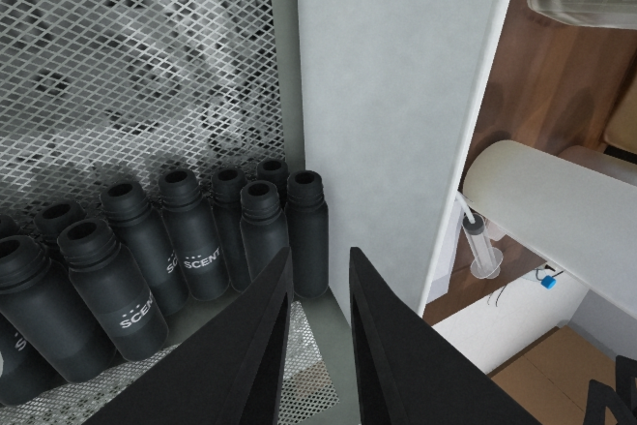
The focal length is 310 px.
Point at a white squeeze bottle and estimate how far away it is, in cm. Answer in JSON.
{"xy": [624, 237], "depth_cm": 18.9}
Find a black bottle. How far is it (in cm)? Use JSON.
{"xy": [304, 199], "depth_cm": 15.1}
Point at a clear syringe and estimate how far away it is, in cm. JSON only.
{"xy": [481, 253], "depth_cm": 33.0}
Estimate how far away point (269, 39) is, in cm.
15.1
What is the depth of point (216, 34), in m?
0.138
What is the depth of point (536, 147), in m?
0.323
